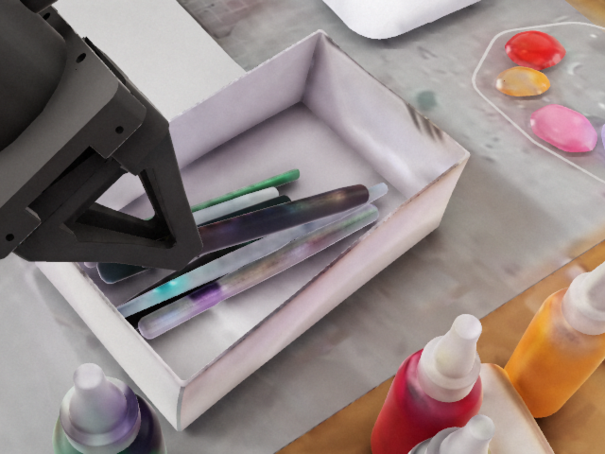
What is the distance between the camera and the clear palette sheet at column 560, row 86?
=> 49.0 centimeters
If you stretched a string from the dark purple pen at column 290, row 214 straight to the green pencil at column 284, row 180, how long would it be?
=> 5.9 centimeters
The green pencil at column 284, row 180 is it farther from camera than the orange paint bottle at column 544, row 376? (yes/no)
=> Yes
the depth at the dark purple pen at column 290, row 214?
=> 36.4 centimeters
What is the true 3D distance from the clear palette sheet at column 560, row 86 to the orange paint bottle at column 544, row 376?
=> 21.1 centimeters
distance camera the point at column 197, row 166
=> 42.9 centimeters
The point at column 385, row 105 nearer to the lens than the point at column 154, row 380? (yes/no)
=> No
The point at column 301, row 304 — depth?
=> 34.4 centimeters
